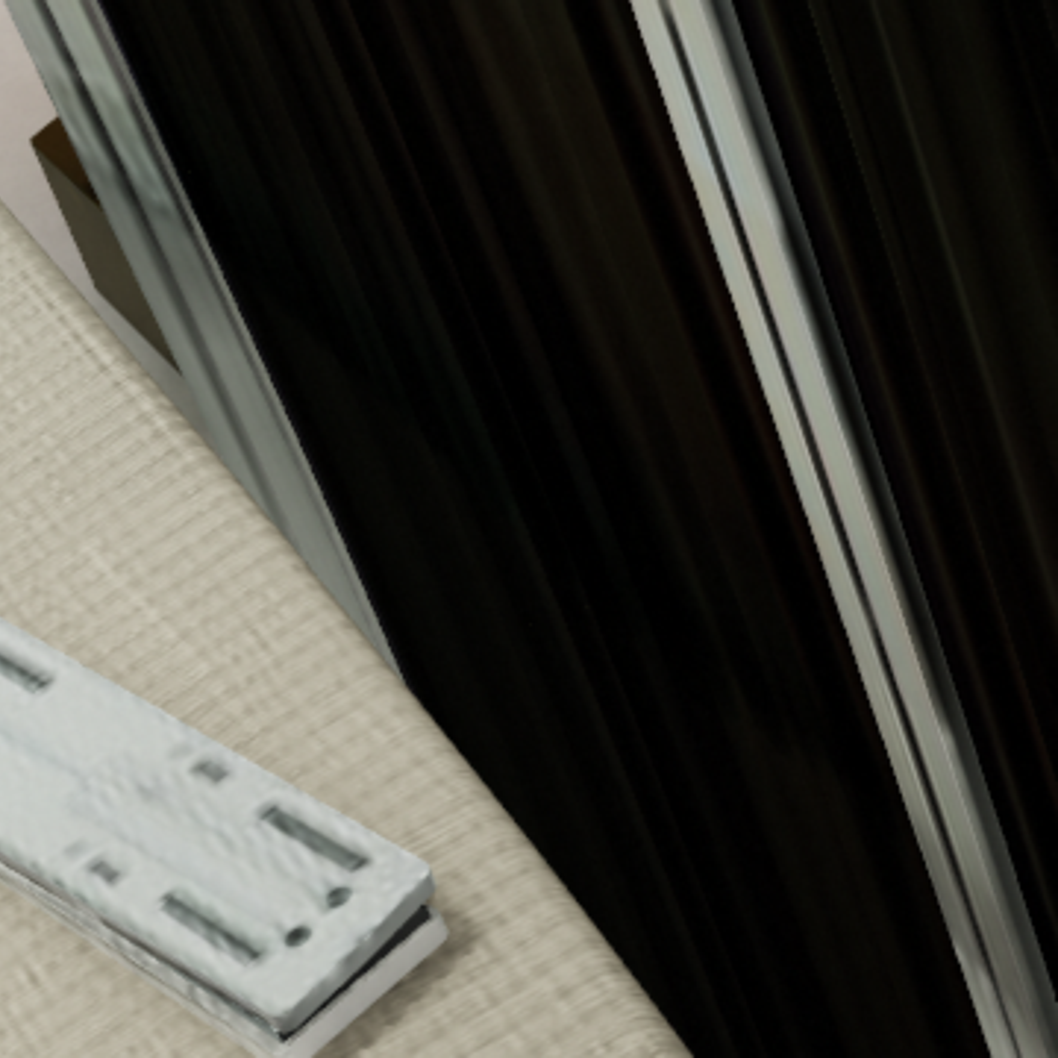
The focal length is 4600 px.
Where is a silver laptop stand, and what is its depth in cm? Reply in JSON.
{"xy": [24, 745], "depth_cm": 128.9}
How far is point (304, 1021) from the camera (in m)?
1.180
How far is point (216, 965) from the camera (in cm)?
119.4
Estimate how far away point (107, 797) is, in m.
1.258
